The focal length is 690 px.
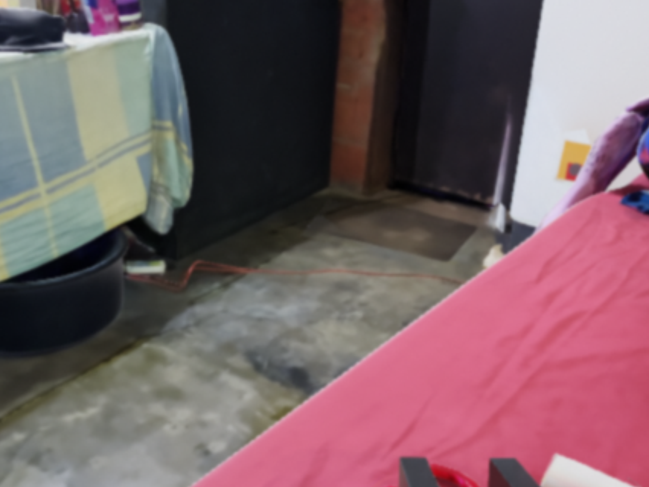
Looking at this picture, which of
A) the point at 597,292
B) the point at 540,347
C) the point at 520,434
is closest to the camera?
the point at 520,434

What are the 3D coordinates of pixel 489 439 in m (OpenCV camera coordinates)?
(0.092, 0.109, 0.380)

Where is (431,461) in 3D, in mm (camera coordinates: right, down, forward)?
(57, 116, 363)

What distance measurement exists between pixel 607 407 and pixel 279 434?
0.636 ft

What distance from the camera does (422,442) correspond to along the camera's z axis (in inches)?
14.84

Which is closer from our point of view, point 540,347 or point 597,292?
point 540,347

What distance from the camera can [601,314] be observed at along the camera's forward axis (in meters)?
0.505

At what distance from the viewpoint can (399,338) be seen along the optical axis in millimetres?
472

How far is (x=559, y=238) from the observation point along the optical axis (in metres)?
0.625

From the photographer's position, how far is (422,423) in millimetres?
391

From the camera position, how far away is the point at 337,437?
1.244 ft

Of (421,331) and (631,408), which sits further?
(421,331)

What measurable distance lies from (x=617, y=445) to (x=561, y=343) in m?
0.102

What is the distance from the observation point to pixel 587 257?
58.9 centimetres

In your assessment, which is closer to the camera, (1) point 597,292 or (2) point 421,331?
(2) point 421,331

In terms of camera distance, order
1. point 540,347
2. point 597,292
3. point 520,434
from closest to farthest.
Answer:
1. point 520,434
2. point 540,347
3. point 597,292

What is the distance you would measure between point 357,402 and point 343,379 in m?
0.024

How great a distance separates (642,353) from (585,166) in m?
0.324

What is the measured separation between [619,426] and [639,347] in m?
0.093

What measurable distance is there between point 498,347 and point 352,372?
0.103 meters

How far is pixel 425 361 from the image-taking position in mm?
448

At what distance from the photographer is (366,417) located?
0.395 m

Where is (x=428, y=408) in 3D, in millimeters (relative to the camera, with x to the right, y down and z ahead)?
(61, 97, 403)
